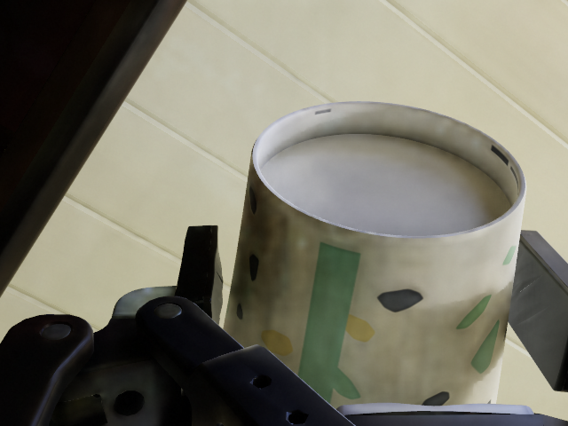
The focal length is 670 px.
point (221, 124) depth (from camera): 49.8 cm.
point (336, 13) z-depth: 48.9 cm.
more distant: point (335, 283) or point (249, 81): Point (249, 81).
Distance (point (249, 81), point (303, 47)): 4.7 cm.
